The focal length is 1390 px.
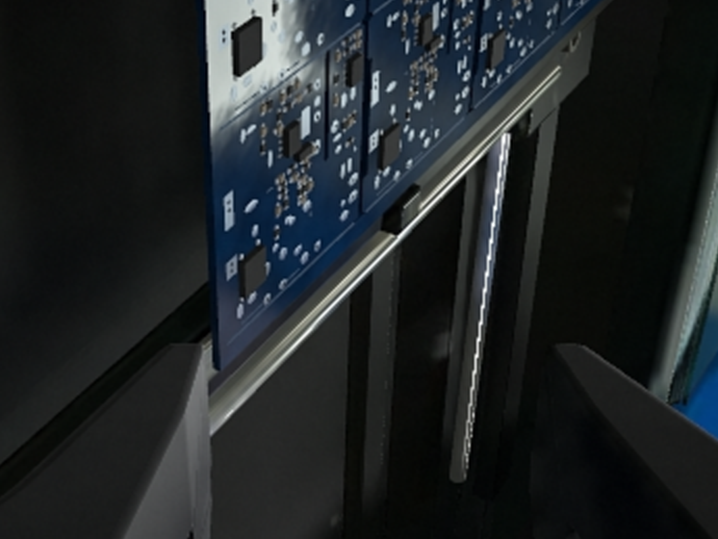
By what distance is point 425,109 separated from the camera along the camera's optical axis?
28.7 cm

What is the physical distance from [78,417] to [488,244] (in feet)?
0.783

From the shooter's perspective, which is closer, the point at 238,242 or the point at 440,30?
the point at 238,242

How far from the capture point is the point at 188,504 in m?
0.090

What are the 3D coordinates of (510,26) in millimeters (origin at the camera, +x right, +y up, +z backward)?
(34, 54, -316)

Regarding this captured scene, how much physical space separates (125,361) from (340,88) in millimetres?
61

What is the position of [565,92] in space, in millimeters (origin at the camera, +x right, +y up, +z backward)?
(61, 53, -422)

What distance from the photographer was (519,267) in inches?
18.40

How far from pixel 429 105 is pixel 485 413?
0.238 m

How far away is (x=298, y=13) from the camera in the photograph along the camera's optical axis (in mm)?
227

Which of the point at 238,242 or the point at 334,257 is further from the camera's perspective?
the point at 334,257

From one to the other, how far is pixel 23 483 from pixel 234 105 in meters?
0.150

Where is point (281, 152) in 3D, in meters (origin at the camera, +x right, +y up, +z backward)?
(-0.013, 0.020, -0.237)

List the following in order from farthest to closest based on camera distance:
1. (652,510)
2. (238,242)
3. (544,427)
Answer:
(238,242), (544,427), (652,510)

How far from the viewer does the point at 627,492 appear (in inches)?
3.13

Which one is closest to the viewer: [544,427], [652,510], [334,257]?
[652,510]

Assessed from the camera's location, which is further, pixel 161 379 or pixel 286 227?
pixel 286 227

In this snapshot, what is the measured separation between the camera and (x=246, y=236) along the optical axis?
0.770ft

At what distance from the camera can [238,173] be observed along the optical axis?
22.6cm

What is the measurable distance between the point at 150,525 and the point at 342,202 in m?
0.192

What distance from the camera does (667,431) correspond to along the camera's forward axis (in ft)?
0.272

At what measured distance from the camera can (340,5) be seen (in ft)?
0.786

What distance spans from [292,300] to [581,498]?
171 millimetres
